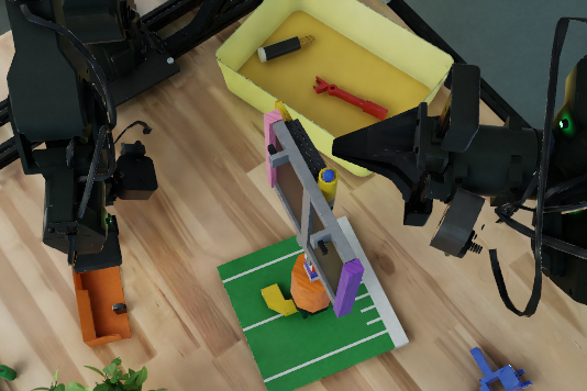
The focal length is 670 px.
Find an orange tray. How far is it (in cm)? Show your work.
Position in the image: (106, 302)
Opposite edges: (78, 307), (125, 300)
Size in the image = sqrt((125 - 78)^2 + (307 - 300)^2) = 48 px
Actual size: about 5.8 cm
Depth = focal length * actual size / size in the image = 670 * 5.8 / 48 = 81.0 cm
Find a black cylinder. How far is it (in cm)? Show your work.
Position in the image: (286, 44)
Opposite edges: (259, 55), (314, 37)
Size in the image = sqrt((314 - 259)^2 + (55 - 37)^2) = 58 px
Actual size: about 8.1 cm
Depth = focal length * actual size / size in the image = 670 * 8.1 / 58 = 93.6 cm
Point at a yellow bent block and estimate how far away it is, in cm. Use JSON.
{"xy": [279, 305], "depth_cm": 76.2}
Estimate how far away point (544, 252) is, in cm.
50.2
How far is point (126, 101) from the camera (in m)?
0.905
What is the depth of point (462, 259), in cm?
80.4
